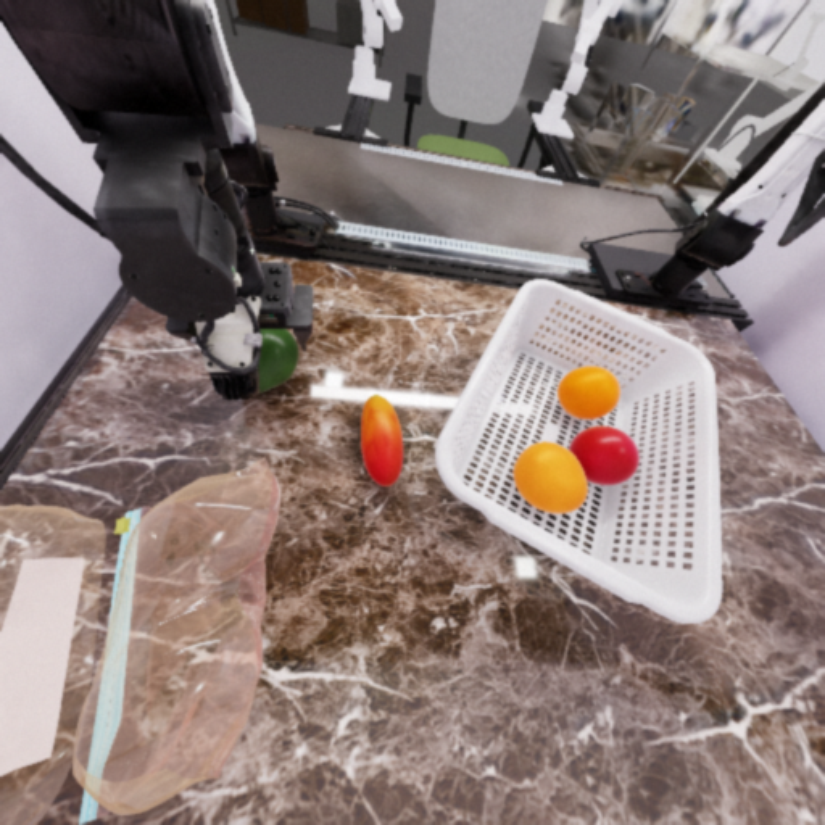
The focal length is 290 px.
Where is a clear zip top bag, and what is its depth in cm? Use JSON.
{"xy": [186, 609], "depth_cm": 19.1}
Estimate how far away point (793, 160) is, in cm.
41.4
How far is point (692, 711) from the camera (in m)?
0.291
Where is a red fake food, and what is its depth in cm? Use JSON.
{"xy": [600, 456], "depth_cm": 33.9}
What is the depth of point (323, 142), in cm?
74.3
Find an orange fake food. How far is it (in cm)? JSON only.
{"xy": [603, 393], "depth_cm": 37.5}
